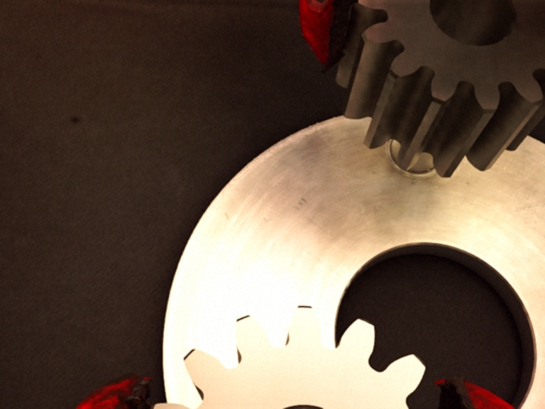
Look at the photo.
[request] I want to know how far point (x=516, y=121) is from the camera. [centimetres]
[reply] 11.2 cm
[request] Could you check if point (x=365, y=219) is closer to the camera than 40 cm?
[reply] Yep
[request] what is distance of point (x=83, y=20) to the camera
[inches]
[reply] 8.2 in
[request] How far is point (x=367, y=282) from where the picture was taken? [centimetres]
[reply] 17.5 cm
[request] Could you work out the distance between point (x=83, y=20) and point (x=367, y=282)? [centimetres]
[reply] 12.5 cm
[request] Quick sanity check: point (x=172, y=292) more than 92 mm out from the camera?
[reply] Yep
